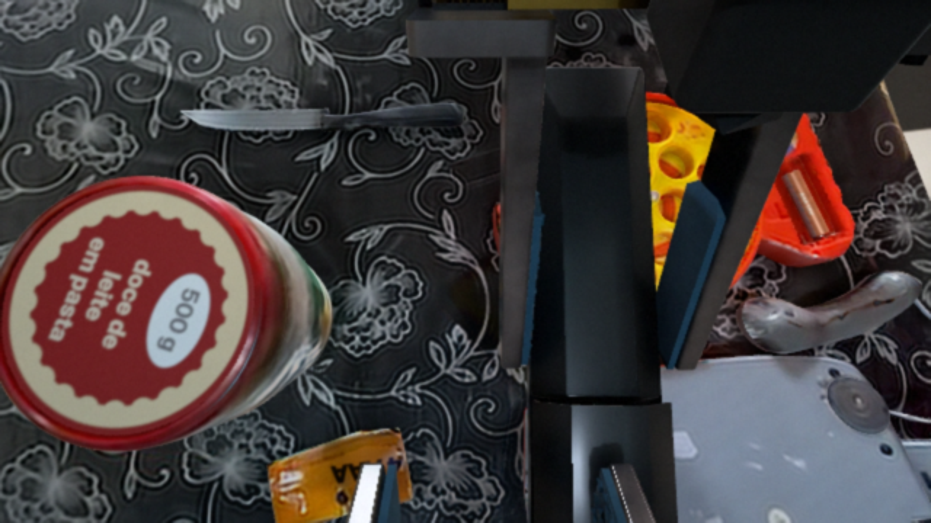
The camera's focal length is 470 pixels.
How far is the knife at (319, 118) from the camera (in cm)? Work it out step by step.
Physical span: about 18.6 cm
Edges: (196, 122), (463, 114)
Apparent span = sqrt((463 - 196)^2 + (122 - 114)^2) = 267 px
Depth = focal length * physical span / apparent span = 470 * 18.6 / 267 = 32.7 cm
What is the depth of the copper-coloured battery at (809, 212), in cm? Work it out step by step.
Physical span: about 4.3 cm
Edges: (789, 172), (821, 236)
Apparent span = sqrt((821 - 789)^2 + (236 - 172)^2) = 72 px
Depth = focal length * physical span / apparent span = 470 * 4.3 / 72 = 28.1 cm
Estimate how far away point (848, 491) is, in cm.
22.6
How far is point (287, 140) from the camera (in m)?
0.325
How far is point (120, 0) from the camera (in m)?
0.343
